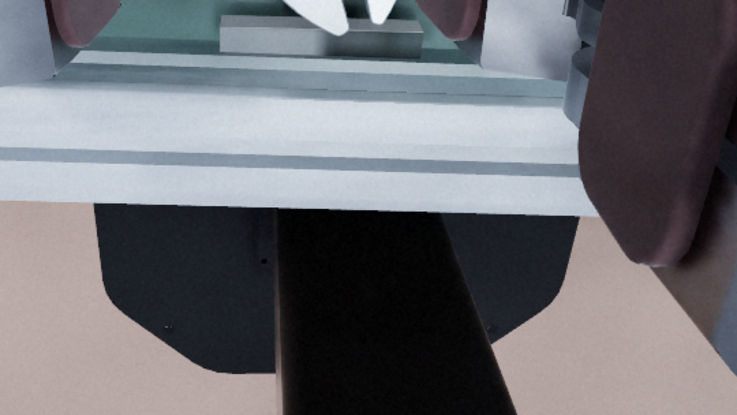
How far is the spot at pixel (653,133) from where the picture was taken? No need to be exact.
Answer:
7 centimetres.
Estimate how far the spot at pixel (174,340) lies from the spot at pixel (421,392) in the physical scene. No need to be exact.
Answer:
48 centimetres.
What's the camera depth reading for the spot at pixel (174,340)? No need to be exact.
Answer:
86 centimetres.
